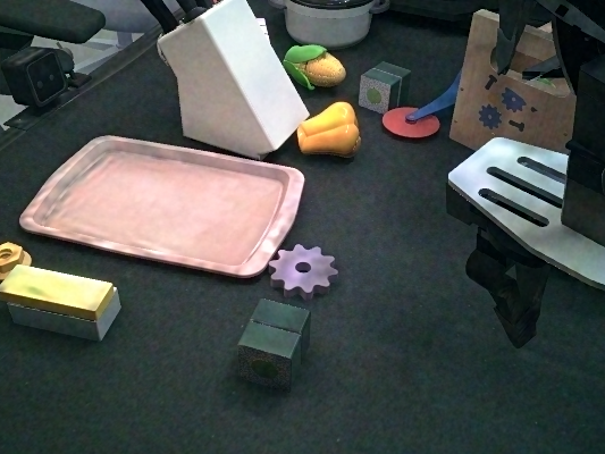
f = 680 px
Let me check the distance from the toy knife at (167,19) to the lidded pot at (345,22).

274 millimetres

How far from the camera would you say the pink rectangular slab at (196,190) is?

615 millimetres

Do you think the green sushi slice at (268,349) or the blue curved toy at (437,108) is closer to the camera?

The green sushi slice

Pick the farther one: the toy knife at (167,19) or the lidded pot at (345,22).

The lidded pot

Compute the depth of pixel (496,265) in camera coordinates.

348 millimetres

